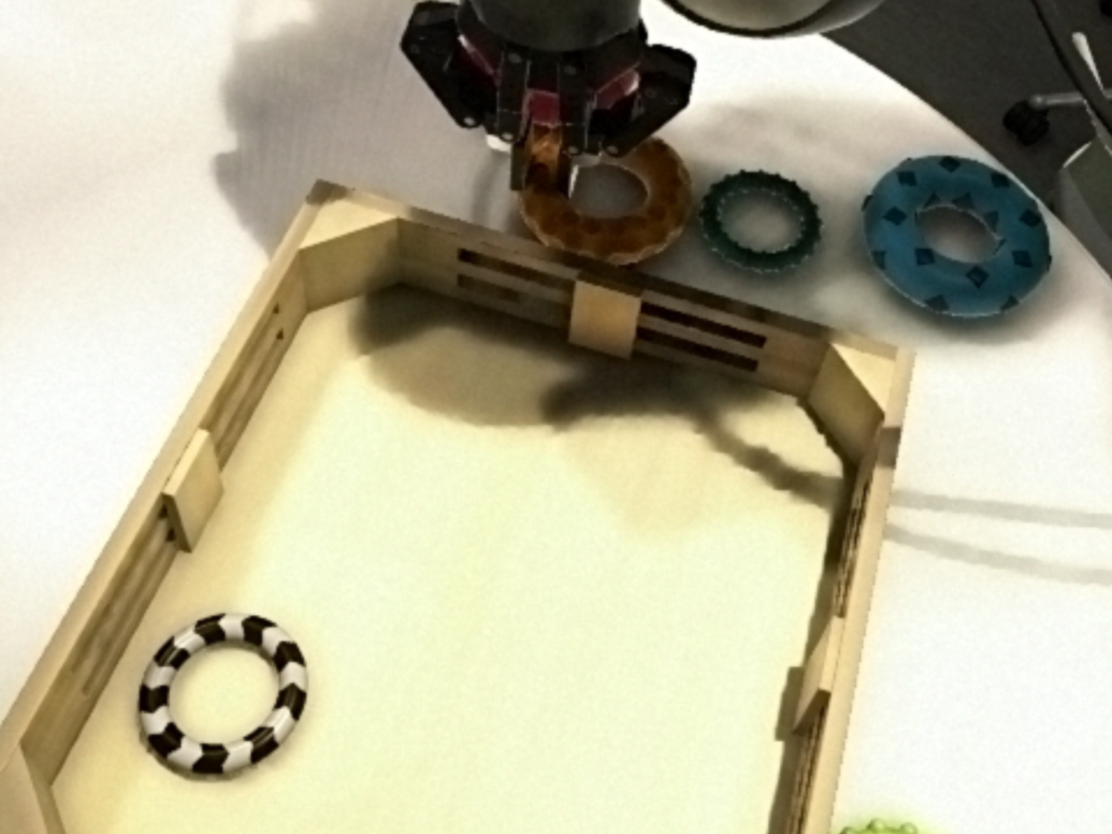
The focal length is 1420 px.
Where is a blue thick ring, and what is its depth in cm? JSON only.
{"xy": [969, 286], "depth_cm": 68.9}
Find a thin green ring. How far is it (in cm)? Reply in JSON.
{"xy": [774, 182], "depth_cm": 73.3}
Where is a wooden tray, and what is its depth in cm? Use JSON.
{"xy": [688, 591], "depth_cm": 59.6}
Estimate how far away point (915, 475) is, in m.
0.650
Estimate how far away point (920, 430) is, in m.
0.665
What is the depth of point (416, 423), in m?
0.626
